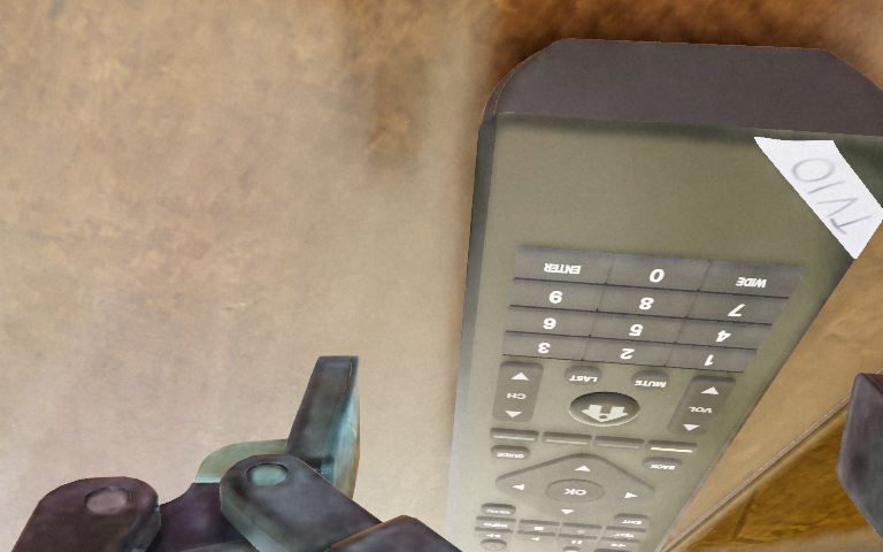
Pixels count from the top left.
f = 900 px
pixel (639, 505) in-plane gripper correction	2cm to the right; 4cm down
fingertip offset to pixel (83, 258)	10cm to the left; 2cm up; 2cm forward
measured fingertip distance to pixel (60, 337)	12cm
viewer distance to pixel (639, 505)	21cm
